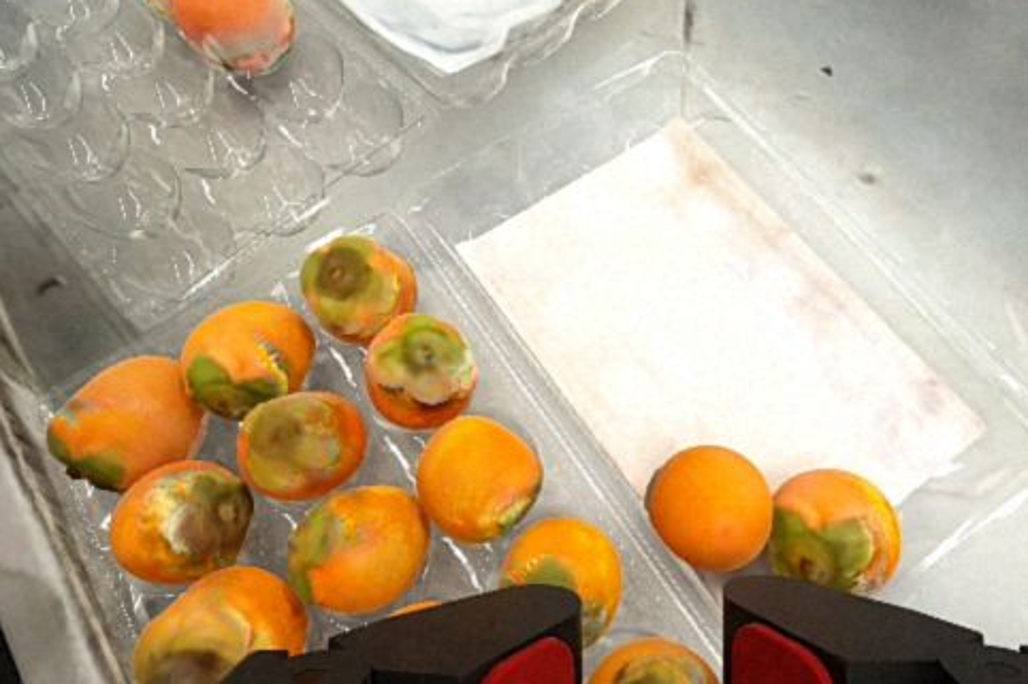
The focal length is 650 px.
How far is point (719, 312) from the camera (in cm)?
27.8
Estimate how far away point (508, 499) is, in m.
0.213
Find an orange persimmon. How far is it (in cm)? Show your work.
Location: (352, 538)
Edge pixels: (287, 549), (428, 549)
Apparent span = 428 − 287 = 141 px
True span ≈ 4.4 cm
Depth = focal length × true span ÷ apparent span = 650 × 4.4 ÷ 141 = 20.3 cm
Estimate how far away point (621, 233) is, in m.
0.294
